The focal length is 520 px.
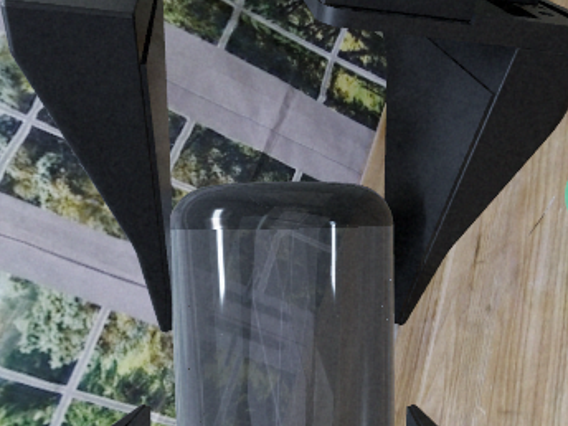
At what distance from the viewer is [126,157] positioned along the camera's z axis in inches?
4.14

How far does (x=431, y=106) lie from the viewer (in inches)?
5.28

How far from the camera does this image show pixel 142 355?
716 millimetres

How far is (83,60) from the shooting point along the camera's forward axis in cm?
9.4

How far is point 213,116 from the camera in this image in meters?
0.893

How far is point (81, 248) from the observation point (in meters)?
0.742

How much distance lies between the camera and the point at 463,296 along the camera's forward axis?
0.469 m

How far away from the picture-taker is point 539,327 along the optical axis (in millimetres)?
362

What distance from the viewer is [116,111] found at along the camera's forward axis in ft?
0.327
